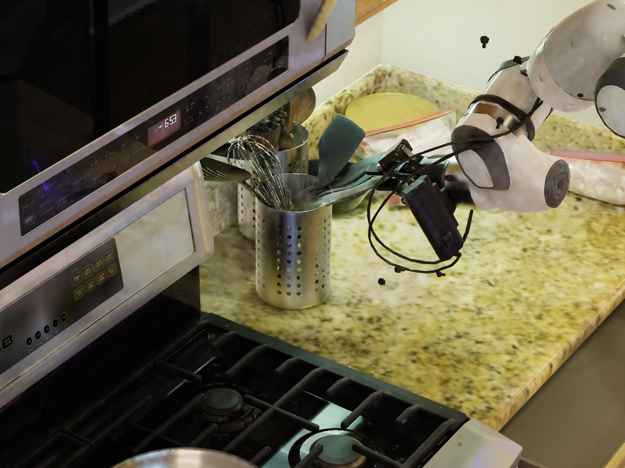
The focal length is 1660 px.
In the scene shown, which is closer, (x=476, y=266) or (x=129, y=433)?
(x=129, y=433)

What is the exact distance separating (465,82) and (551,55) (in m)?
1.04

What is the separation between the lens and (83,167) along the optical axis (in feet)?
5.88

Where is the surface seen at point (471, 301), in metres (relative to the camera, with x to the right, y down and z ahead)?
(0.257, 0.108, 2.673)

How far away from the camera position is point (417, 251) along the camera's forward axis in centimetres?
279.9

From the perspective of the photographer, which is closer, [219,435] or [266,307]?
[219,435]

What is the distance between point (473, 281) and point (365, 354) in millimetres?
281

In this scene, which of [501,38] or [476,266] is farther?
[501,38]

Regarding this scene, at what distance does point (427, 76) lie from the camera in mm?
3136

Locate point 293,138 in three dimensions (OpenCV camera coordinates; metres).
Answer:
(-0.033, -0.163, 2.821)

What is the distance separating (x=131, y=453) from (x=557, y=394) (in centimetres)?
80.1

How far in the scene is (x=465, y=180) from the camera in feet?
7.81

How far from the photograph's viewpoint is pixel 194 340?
254.9cm

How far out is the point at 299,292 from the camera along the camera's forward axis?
2643mm

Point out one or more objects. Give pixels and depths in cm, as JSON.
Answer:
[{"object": "metal whisk", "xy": [240, 141], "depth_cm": 255.7}, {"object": "dark teal spatula", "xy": [332, 147], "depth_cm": 263.7}, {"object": "metal utensil holder", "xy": [310, 221], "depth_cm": 255.9}, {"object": "stove grate", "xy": [447, 415], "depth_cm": 238.9}]

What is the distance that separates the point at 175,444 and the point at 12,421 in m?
0.23

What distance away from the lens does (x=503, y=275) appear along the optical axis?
2742 millimetres

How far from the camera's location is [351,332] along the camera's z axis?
2588 mm
